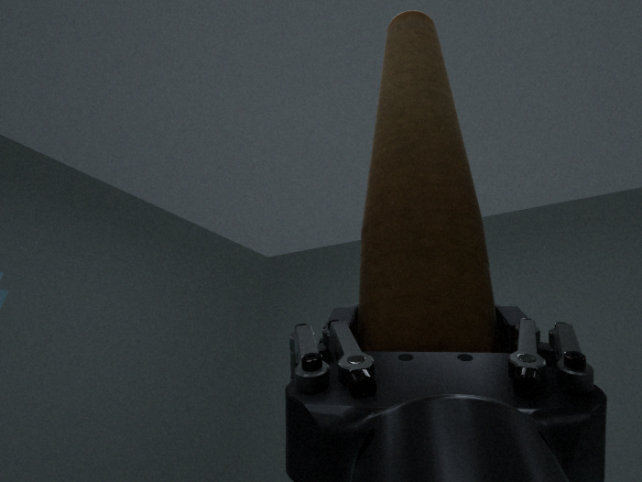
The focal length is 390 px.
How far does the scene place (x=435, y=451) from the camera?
74mm

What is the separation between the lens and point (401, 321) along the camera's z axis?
0.169m

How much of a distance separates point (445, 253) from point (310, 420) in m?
0.095

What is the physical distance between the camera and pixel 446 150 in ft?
0.659

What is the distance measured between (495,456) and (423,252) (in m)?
0.112

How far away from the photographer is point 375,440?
9.0 centimetres

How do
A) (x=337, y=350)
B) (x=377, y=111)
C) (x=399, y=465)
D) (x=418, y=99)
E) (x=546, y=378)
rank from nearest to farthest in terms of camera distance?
(x=399, y=465), (x=546, y=378), (x=337, y=350), (x=418, y=99), (x=377, y=111)

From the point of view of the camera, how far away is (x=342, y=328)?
0.151 metres

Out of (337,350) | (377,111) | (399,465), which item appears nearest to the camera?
(399,465)

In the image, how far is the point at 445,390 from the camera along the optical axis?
0.377ft

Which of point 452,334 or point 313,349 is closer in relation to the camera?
point 313,349

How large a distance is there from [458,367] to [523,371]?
0.076ft

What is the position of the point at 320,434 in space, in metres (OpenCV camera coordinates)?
(0.001, 0.050, 0.110)

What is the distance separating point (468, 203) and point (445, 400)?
0.411 feet

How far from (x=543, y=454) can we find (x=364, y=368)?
0.053 m

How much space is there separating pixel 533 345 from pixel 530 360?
0.042ft

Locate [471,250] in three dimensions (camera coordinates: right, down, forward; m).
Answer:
(0.071, 0.005, 0.179)

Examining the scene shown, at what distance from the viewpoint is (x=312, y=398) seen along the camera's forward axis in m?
0.118

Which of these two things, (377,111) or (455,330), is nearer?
(455,330)

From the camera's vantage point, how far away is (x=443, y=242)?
176 millimetres

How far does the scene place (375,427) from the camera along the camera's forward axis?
0.312 feet

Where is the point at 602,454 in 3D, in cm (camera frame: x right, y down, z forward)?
(7.8, 5.9, 10.4)

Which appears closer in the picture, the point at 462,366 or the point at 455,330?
the point at 462,366
